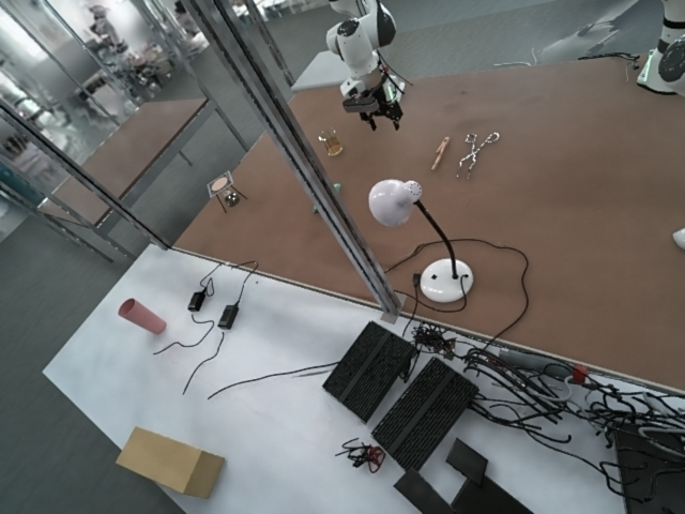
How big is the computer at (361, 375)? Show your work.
Actual size: about 22.8 cm
Endpoints: (342, 406), (391, 330)
Apparent size = sqrt((391 - 342)^2 + (406 - 330)^2) = 90 px
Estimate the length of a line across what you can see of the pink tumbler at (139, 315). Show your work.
Actual size: about 17.8 cm
Endpoints: (122, 304), (163, 331)
Apparent size = sqrt((163 - 122)^2 + (331 - 304)^2) = 49 px
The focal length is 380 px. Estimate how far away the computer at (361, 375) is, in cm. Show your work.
Distance from the camera = focal length * actual size / apparent size = 380 * 22.8 / 90 = 96.3 cm
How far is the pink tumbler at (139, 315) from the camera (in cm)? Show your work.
Distance from the camera = focal length * actual size / apparent size = 380 * 17.8 / 49 = 138.0 cm
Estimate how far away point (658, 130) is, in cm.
111.0
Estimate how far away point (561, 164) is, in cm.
117.7
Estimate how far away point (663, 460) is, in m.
0.660
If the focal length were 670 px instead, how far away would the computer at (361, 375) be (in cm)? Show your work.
Distance from the camera = focal length * actual size / apparent size = 670 * 22.8 / 90 = 169.7 cm
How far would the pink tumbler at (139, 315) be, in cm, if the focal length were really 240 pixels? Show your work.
Distance from the camera = focal length * actual size / apparent size = 240 * 17.8 / 49 = 87.2 cm
